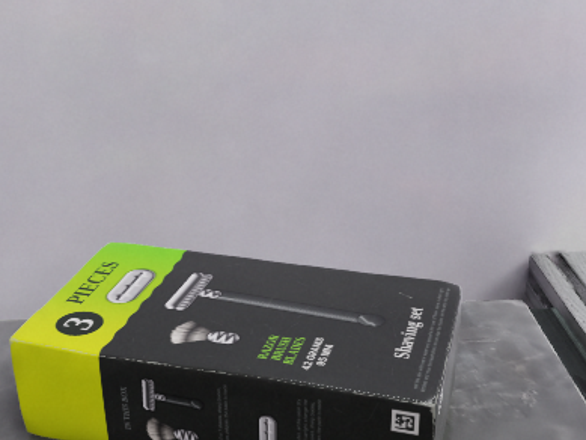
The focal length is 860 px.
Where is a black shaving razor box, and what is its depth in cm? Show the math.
Position in the image: (170, 354)
Endpoints: (28, 318), (450, 399)
Apparent size = √((450 − 28)² + (399 − 318)²) = 430 px
Real size ≈ 18.3 cm
Distance from the camera = focal length × real size / apparent size = 860 × 18.3 / 430 = 36.6 cm
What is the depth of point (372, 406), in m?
0.323
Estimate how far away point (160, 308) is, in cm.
38.5
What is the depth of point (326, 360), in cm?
34.3
